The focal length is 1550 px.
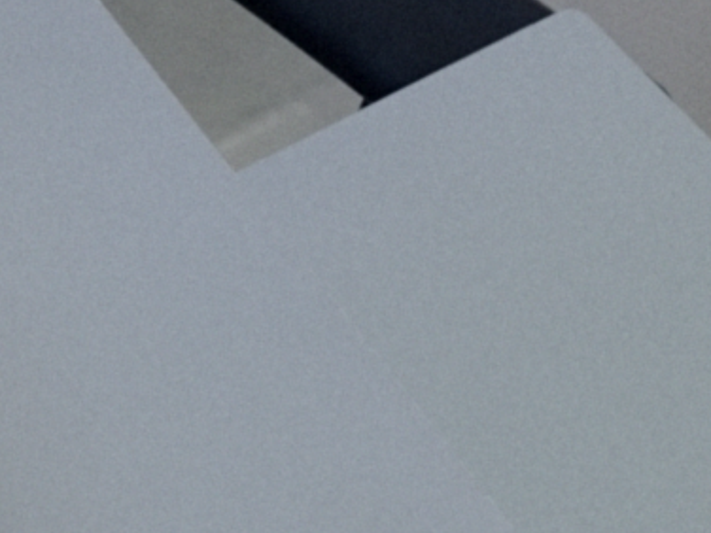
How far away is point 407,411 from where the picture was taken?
0.702 ft

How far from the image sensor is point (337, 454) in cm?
21.0

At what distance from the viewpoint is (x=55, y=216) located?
23.4 cm

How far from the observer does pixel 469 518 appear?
0.205 meters

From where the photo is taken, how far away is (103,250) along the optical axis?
0.754 feet

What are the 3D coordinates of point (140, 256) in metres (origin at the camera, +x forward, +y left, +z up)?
(0.229, 0.032, 0.002)

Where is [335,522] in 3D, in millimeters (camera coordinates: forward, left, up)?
(204, 3, -34)

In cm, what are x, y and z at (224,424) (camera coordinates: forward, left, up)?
(21.3, 1.8, -2.2)

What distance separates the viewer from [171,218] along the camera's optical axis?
233 mm

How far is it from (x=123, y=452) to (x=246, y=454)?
17mm

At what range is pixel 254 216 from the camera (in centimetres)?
23.3

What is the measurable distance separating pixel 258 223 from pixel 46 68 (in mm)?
48

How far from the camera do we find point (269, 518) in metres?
0.205

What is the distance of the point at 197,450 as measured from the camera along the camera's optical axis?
0.211m

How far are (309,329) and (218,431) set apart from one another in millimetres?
21
